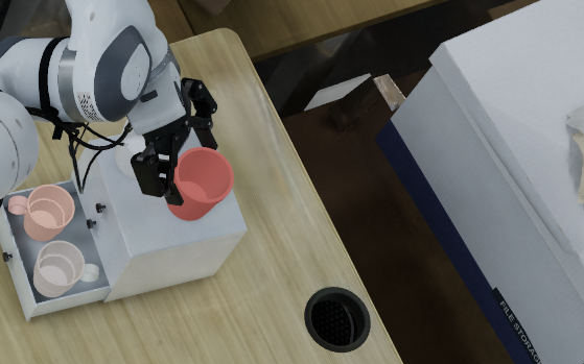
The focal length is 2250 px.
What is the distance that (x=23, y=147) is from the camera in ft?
7.563

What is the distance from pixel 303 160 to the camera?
11.616 ft

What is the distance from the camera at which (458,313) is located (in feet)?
11.529

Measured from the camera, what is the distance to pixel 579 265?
3.047 meters

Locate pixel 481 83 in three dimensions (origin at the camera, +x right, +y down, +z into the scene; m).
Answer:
(0.262, -0.136, 3.110)

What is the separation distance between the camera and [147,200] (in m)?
2.829

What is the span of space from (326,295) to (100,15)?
682mm

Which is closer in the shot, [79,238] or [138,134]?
[138,134]

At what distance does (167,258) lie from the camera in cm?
284.6

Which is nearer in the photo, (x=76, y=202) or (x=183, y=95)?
(x=183, y=95)

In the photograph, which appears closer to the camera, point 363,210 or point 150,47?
point 150,47

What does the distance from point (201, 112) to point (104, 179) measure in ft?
0.517

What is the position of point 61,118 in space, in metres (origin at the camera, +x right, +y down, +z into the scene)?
(-0.261, -0.072, 2.535)

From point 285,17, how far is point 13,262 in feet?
2.337

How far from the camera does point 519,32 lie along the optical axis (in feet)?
10.394

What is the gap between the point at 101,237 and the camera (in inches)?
113.10

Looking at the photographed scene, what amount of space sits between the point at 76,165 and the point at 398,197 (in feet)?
3.620

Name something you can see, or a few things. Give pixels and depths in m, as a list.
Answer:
- translucent mug (59, 270): 2.923 m
- pink cup (53, 205): 2.934 m
